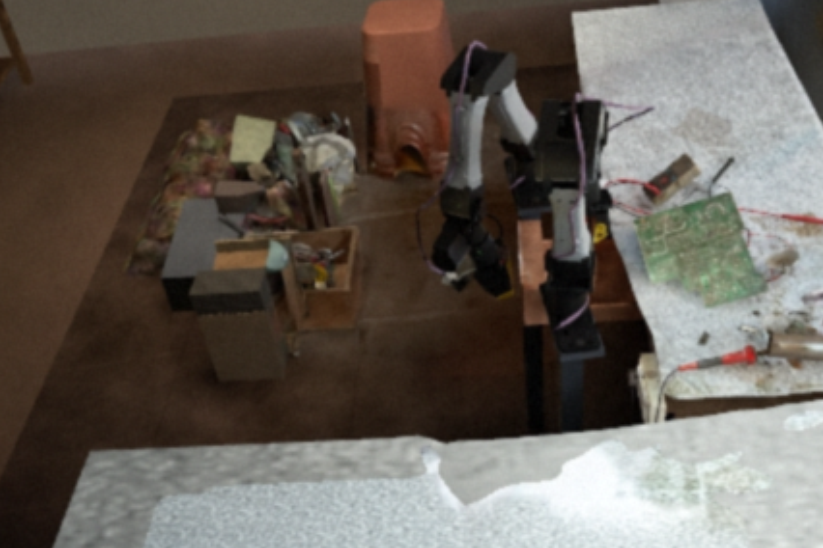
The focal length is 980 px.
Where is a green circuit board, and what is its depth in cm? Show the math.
Location: (711, 222)
Edge pixels: (647, 271), (745, 242)
Size in the image = √((745 - 647)² + (271 - 242)²) = 102 px
Real size ≈ 18.2 cm
Distance = focal length × real size / size in the image = 980 × 18.2 / 102 = 174.9 cm
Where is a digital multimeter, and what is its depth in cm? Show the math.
Location: (686, 172)
Edge pixels: (655, 205), (699, 169)
Size in the image = √((699 - 655)² + (205 - 169)²) = 57 px
Real size ≈ 10.9 cm
Distance = focal length × real size / size in the image = 980 × 10.9 / 57 = 187.4 cm
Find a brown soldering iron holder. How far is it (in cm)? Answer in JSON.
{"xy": [796, 348], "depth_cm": 161.5}
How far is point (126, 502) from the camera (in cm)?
165.1
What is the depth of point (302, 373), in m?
2.933
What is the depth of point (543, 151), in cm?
149.5
